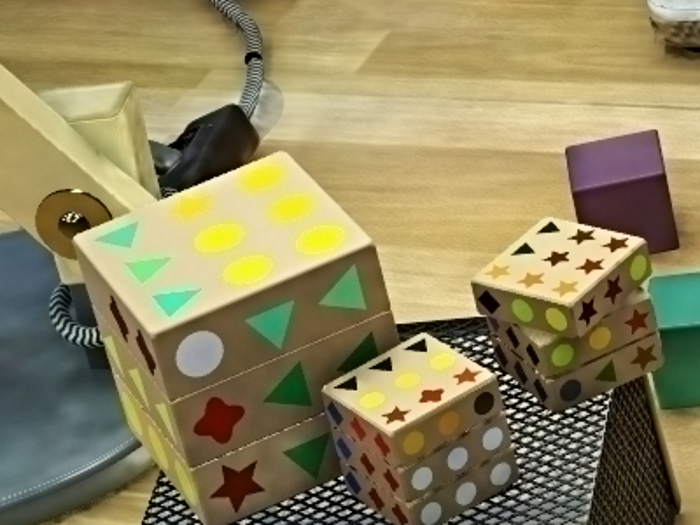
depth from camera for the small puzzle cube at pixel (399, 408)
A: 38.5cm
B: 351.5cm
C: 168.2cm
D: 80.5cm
D
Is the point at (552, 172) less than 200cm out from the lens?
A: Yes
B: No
A
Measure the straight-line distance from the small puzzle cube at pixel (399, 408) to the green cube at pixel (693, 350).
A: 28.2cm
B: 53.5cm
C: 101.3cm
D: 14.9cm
D
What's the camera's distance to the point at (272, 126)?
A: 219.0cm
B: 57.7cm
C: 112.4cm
C
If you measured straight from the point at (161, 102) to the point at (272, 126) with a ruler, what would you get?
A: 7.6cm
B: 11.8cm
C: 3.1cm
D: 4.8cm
D
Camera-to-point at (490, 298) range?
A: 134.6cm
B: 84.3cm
B
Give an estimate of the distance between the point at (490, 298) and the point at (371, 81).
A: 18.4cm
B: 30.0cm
B
